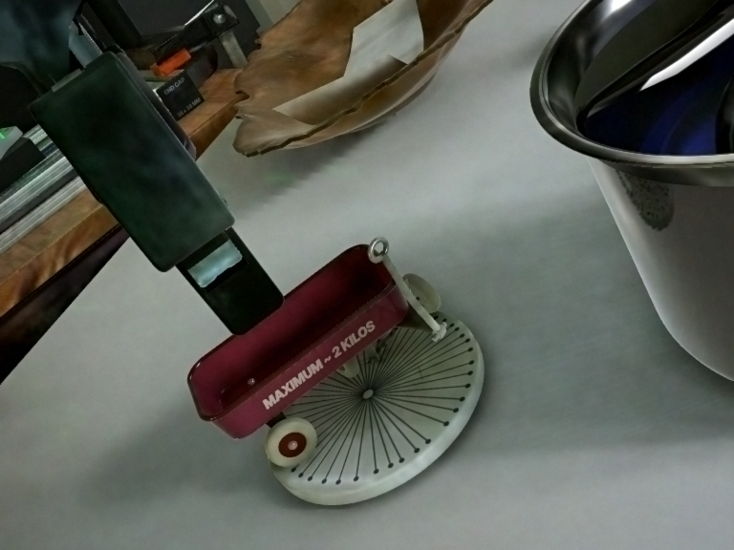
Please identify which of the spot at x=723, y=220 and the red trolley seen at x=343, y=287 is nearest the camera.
the spot at x=723, y=220
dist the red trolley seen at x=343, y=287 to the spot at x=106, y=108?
16.9 centimeters
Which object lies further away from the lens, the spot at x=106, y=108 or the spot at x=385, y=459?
the spot at x=385, y=459
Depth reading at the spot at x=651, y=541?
25.2 centimeters
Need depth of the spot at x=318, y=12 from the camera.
75.2 centimeters
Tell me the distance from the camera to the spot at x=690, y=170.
21.3 centimeters
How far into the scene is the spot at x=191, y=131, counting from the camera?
81.8 centimeters
